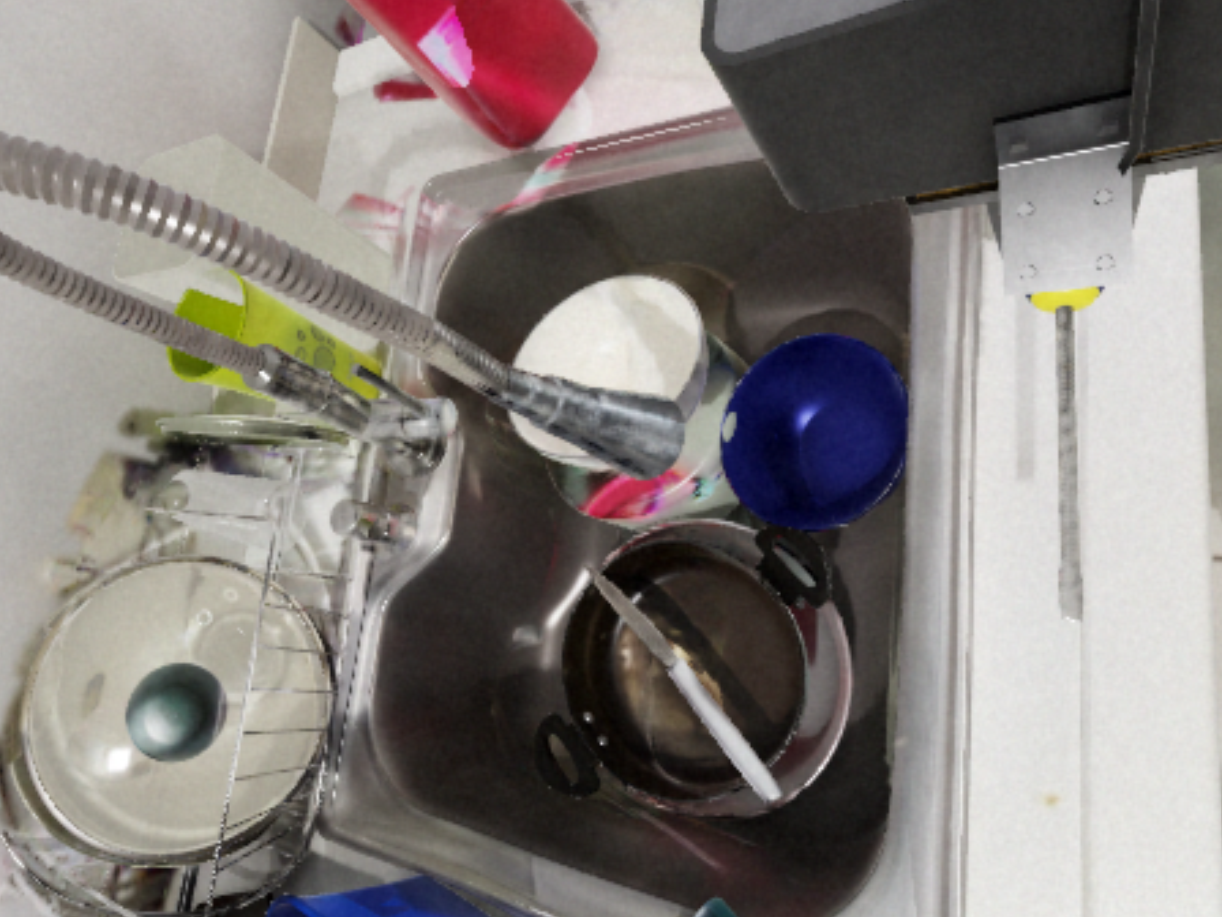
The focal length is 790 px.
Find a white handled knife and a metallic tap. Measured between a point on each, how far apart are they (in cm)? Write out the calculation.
White handled knife: pixel (713, 716), depth ≈ 49.6 cm
Metallic tap: pixel (631, 421), depth ≈ 38.0 cm
Offset across the image ≈ 19.6 cm
Depth offset = 49.6 - 38.0 = 11.6 cm
Straight-line distance = √(offset across the image² + depth offset²) = √(19.6² + 11.6²) = 22.8 cm
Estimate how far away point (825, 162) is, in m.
0.222
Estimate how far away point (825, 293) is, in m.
0.621
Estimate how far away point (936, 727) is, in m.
0.367
